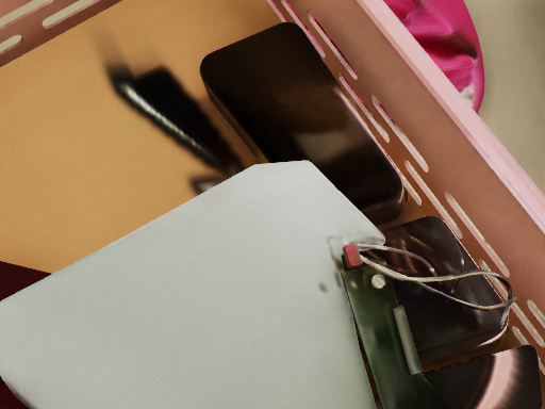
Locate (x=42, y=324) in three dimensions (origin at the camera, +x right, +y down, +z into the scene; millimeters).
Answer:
(-92, 48, 380)

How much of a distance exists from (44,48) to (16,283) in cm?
15.7

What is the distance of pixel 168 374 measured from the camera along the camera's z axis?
382 millimetres

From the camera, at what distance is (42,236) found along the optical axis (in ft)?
1.620

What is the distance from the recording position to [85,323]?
382mm

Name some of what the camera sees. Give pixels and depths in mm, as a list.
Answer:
- white cover (264, 318): 391 mm

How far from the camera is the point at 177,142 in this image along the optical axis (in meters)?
0.506

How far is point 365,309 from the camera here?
39.5 cm

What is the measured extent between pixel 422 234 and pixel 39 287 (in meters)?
0.167

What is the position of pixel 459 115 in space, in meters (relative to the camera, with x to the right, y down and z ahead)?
(0.080, -0.038, 0.411)

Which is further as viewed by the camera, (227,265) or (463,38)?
(463,38)

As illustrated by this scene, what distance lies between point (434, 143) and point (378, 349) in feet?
0.360

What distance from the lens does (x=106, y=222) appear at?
0.492 meters

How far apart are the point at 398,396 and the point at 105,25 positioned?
0.283 metres

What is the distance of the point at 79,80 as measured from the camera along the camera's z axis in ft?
1.752

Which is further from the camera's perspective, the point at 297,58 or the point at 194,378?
the point at 297,58

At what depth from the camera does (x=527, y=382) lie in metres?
0.402

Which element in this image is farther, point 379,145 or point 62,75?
point 62,75
